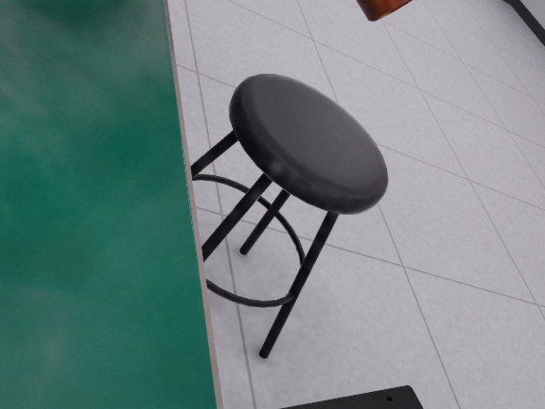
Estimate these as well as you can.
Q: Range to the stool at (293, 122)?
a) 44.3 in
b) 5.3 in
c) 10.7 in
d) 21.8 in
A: a) 44.3 in
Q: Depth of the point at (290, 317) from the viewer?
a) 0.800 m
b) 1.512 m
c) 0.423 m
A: b) 1.512 m
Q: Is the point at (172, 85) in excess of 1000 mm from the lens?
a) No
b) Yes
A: a) No
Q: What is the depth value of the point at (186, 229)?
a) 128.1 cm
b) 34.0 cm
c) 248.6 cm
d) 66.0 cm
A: b) 34.0 cm
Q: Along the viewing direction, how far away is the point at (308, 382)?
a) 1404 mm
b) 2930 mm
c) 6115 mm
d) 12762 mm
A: a) 1404 mm
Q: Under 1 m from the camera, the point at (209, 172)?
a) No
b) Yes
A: a) No
